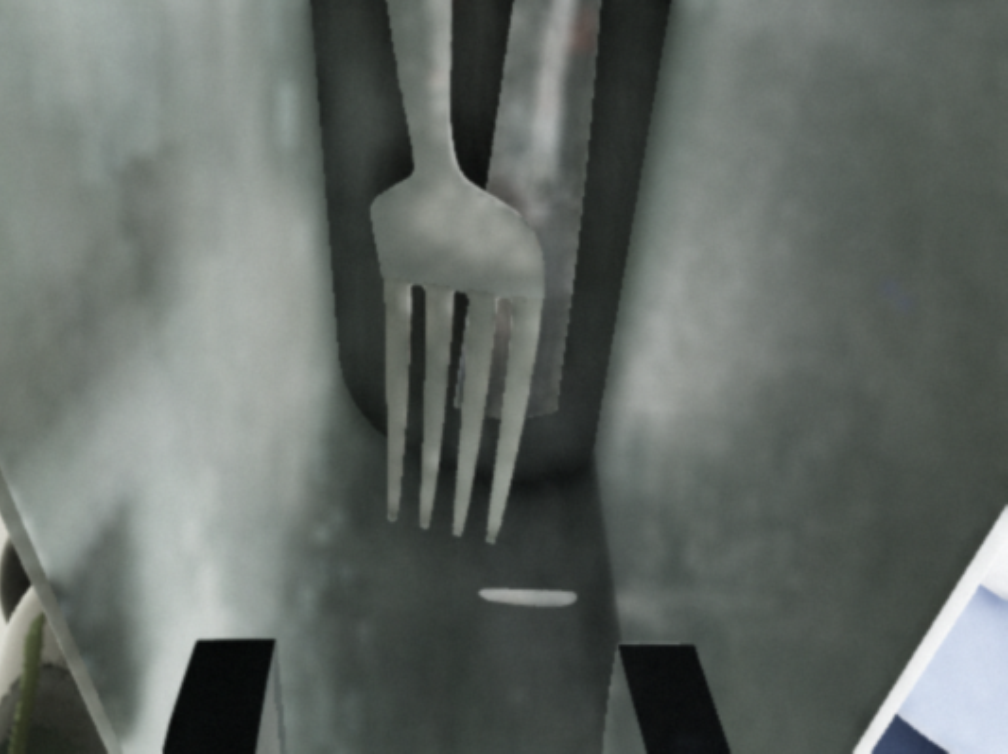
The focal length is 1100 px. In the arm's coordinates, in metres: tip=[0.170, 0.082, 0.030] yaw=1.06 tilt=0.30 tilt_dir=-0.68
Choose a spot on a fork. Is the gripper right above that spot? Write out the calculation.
Fork: pixel (473, 235)
Going straight down, the gripper lands at: (453, 179)
Offset right in the picture: about 0.002 m
Offset up in the picture: about -0.012 m
Picture right, in the arm's axes = (cos(yaw), sin(yaw)) = (cos(1.06), sin(1.06)) = (0.489, 0.872)
Picture up, in the arm's axes = (-sin(yaw), cos(yaw)) = (-0.872, 0.489)
Move = offset right * picture right + offset up * picture up = 0.002 * (0.489, 0.872) + (-0.012) * (-0.872, 0.489) = (0.011, -0.004) m
New position = tip + move = (0.170, 0.082) + (0.011, -0.004) = (0.181, 0.078) m
Distance to move = sqrt(0.011^2 + (-0.004)^2) = 0.012 m
Lined up (within 0.02 m)? 0.012 < 0.02, so yes
